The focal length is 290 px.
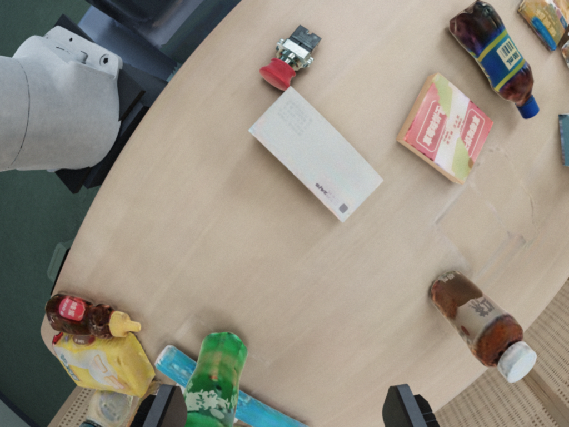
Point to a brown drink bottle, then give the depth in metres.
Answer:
[458,304], 0.294 metres

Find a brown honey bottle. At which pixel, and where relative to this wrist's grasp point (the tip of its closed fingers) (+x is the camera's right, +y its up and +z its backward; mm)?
[81, 319], offset (-291, -76, -226)

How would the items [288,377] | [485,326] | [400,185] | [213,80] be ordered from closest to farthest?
[485,326]
[213,80]
[400,185]
[288,377]

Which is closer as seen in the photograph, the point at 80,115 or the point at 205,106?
the point at 80,115

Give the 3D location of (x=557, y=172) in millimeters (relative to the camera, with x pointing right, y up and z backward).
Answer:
(433, 66, -322)

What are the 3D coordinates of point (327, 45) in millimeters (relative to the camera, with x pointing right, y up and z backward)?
(49, 189, -293)

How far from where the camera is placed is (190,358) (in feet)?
1.263

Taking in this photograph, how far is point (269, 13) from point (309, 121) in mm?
152

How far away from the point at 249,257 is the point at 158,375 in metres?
0.284

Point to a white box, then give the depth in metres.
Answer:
(306, 133), 0.262 metres

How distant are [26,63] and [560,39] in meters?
0.709

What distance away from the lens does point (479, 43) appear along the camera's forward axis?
9.51 inches

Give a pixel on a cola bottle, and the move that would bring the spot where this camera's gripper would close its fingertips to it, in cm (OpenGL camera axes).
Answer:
(509, 77), offset (26.0, 23.5, -13.7)

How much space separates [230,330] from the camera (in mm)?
384

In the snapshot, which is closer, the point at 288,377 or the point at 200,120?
the point at 200,120

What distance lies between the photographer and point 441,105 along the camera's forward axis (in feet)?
0.925

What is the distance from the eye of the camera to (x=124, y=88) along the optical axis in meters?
0.294

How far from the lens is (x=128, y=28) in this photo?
389 millimetres

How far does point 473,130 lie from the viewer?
0.288 m

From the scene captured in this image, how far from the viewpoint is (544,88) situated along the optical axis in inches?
11.46

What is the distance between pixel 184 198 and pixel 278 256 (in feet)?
0.439
